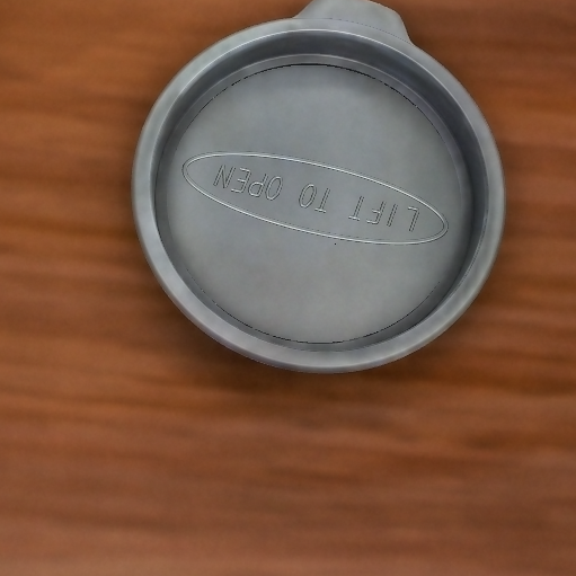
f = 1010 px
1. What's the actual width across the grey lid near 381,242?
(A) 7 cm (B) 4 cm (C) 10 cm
(A)
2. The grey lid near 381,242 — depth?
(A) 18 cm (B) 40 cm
(A)
